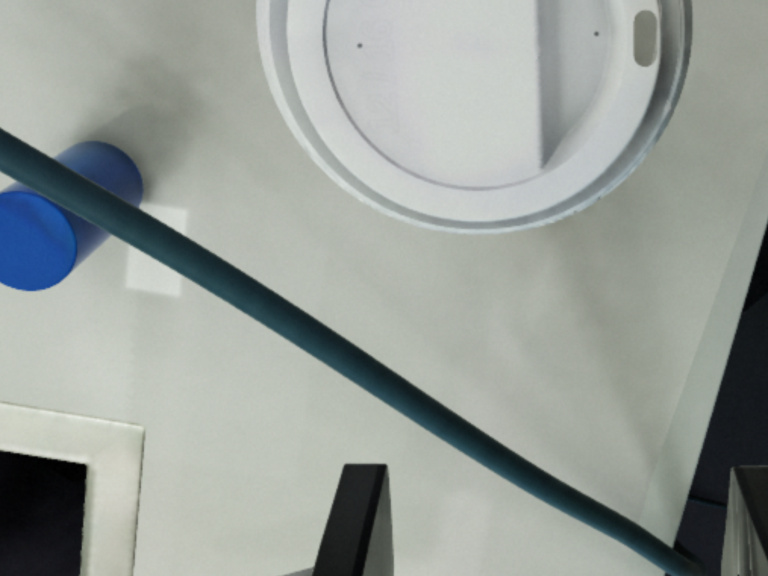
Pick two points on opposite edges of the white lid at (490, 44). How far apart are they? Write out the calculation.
Physical size: about 9.1 cm
Opposite edges: (259, 44), (691, 44)
Size in the image = 691 - 259 = 432 px
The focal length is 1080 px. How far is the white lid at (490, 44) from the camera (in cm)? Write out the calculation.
Distance from the camera = focal length * physical size / size in the image = 1080 * 9.1 / 432 = 22.8 cm
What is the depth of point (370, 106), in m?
0.222
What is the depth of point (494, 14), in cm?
21.5
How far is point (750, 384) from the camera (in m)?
1.380
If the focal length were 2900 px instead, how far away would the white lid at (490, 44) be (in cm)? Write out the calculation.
Distance from the camera = focal length * physical size / size in the image = 2900 * 9.1 / 432 = 61.1 cm
